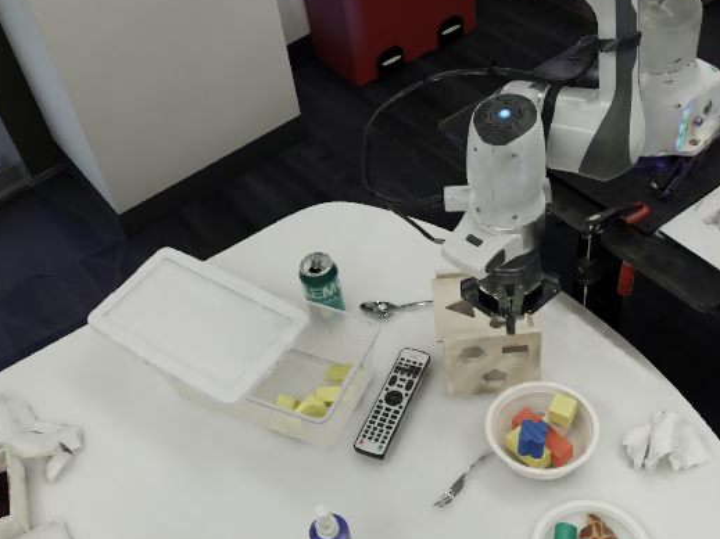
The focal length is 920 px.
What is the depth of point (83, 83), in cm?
257.0
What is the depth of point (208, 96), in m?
2.83
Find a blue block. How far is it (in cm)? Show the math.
Pixel: (530, 428)
Edge pixels: (529, 455), (534, 422)
Span in the image = sqrt((534 - 529)**2 + (455 - 422)**2) = 33 px
Actual span ~ 4.8 cm
Distance from the camera = focal length * actual span / span in the image = 920 * 4.8 / 33 = 133.8 cm
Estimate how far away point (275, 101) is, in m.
2.99
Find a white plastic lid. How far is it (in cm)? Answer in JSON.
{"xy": [235, 316], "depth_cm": 144.7}
